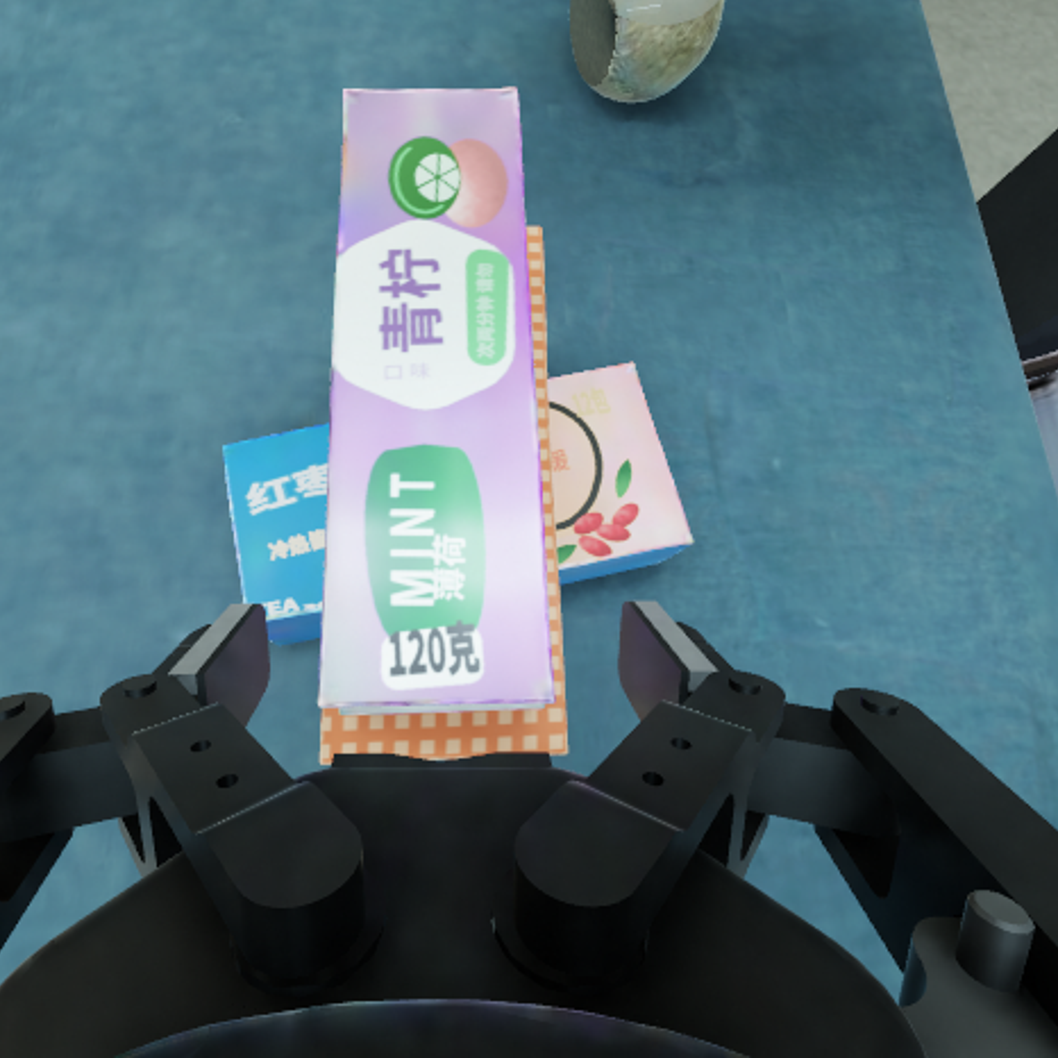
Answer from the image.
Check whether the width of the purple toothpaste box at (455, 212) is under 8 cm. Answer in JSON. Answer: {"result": true}
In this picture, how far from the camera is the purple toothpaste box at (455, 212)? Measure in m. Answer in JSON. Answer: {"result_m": 0.177}
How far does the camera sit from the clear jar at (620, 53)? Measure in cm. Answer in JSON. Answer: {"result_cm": 37.4}
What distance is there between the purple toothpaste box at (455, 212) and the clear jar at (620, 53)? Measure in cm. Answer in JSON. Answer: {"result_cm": 29.5}
